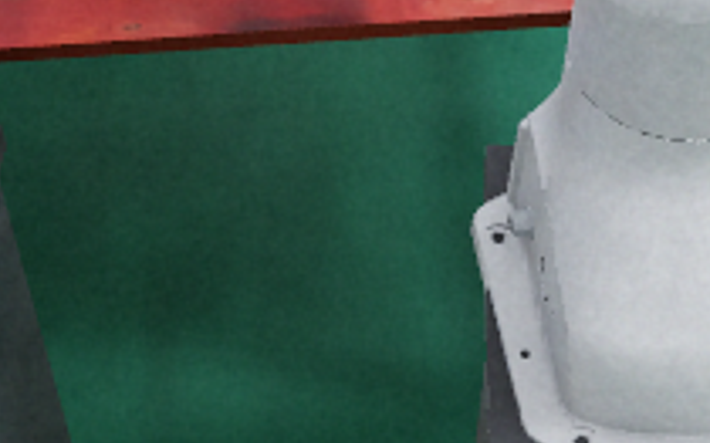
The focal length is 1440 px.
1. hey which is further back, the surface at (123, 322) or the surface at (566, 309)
surface at (123, 322)
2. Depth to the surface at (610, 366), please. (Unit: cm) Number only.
69.9
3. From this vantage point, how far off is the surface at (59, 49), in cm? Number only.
93.8
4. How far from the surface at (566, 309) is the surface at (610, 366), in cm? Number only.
3.4
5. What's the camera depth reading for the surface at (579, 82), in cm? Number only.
69.2
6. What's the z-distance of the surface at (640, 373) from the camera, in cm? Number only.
69.7
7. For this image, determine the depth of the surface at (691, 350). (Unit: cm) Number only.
69.0
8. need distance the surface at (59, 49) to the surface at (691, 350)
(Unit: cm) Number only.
46.4
